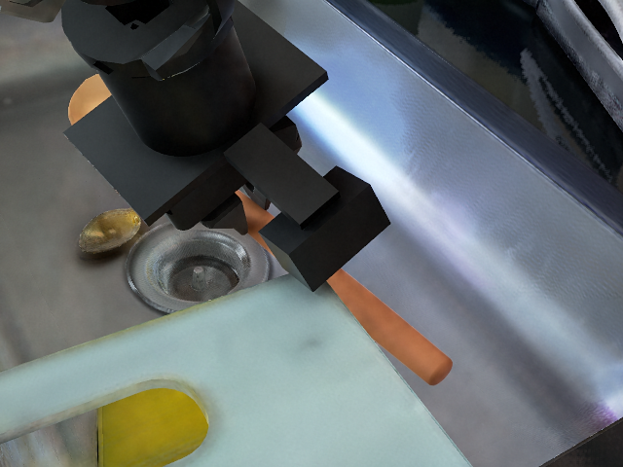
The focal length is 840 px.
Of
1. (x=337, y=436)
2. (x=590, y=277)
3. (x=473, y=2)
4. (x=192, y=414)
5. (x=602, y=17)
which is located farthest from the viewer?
(x=473, y=2)

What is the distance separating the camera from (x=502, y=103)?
47.5 cm

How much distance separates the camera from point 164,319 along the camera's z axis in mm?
318

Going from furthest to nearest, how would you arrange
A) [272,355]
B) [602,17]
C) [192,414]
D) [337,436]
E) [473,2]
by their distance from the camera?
[473,2] > [602,17] > [192,414] > [272,355] > [337,436]

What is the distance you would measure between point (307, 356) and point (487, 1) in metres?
0.354

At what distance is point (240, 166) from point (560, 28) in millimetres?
286

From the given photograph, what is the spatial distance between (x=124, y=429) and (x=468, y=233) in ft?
0.795

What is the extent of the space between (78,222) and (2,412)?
0.285 metres

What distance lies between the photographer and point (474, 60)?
0.509m

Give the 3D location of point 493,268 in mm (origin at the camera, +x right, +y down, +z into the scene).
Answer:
(111, 21, 510)

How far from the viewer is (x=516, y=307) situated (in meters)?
0.494

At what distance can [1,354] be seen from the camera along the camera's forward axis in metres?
0.460

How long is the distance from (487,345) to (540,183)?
3.97 inches

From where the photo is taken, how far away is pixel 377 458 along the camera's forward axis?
27.8 cm

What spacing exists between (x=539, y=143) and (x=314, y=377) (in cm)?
22.4

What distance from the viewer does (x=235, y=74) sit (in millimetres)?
338

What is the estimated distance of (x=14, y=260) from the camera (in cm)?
52.3

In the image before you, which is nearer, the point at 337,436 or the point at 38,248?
the point at 337,436

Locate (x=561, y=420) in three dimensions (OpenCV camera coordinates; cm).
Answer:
(13.6, 10.2, 45.3)

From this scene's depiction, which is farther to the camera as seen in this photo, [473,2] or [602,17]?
[473,2]

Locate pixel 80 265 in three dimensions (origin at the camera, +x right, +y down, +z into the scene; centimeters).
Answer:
(-14.4, 2.0, 52.6)

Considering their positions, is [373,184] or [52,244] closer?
[52,244]

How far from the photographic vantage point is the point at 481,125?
49.4 cm
